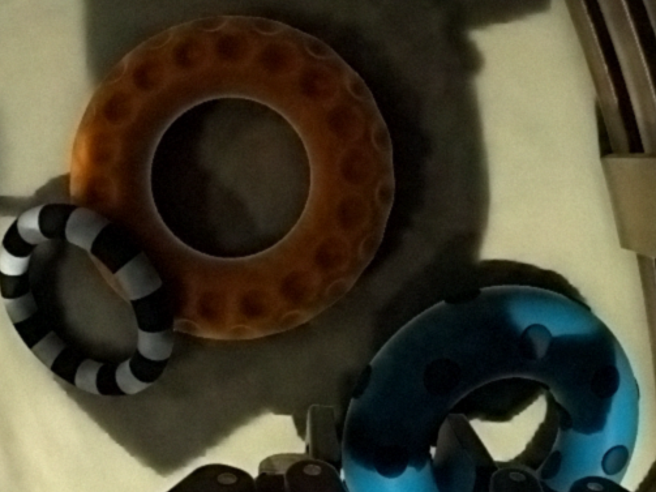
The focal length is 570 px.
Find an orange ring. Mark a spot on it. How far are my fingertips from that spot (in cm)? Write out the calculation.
Where the fingertips would meet: at (388, 437), depth ≈ 16.7 cm
Orange ring: at (164, 65), depth ≈ 13.4 cm
Forward = object depth - fingertip depth = 13.4 - 16.7 = -3.3 cm
Right of the fingertips ≈ -6.2 cm
Down from the fingertips ≈ -10.0 cm
Straight-line distance = sqrt(forward^2 + right^2 + down^2) = sqrt((-3.3)^2 + (-6.2)^2 + (-10.0)^2) = 12.2 cm
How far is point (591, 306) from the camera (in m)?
0.167
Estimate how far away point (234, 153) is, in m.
0.160
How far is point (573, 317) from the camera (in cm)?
14.3
